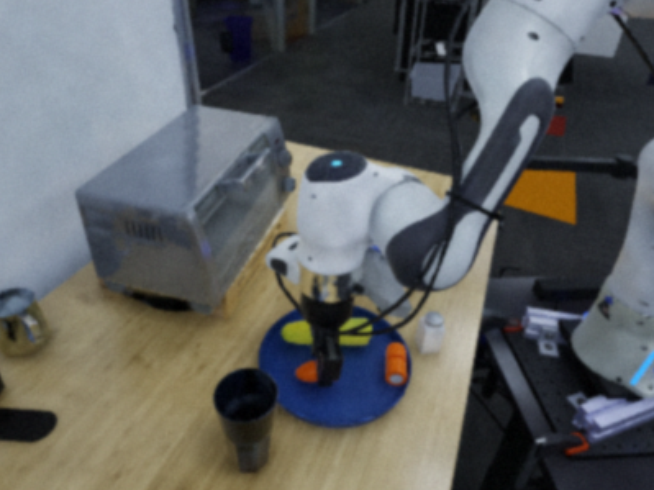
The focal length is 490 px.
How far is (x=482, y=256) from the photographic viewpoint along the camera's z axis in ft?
3.468

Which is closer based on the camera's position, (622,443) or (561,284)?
(622,443)

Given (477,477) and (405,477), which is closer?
(405,477)

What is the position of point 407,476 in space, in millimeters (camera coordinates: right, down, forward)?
(106, 304, 661)

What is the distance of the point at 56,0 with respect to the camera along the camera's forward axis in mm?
829

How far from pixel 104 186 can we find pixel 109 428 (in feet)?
1.155

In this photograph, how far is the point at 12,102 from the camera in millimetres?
796

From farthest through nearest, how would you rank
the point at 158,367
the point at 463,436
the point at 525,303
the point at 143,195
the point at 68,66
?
1. the point at 463,436
2. the point at 525,303
3. the point at 68,66
4. the point at 158,367
5. the point at 143,195

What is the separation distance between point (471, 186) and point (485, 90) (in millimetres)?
103

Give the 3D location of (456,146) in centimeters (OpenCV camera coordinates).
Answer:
(13.7, -10.5, 51.2)

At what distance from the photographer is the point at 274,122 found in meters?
0.976

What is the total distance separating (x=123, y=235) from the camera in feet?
2.472

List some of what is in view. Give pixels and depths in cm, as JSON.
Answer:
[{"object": "dark cup", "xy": [249, 417], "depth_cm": 66.5}, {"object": "wooden stand", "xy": [281, 225], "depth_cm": 104.1}, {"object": "grey toaster oven", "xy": [236, 184], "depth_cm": 75.8}, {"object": "white shaker", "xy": [428, 331], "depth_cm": 79.7}, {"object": "small steel pitcher", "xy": [9, 326], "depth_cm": 74.4}]

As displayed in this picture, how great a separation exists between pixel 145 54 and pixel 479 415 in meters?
1.513

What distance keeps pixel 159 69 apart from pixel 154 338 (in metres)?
0.653

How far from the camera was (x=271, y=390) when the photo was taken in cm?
62.4

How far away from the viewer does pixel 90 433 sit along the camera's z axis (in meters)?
0.684

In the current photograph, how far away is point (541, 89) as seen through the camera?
19.03 inches
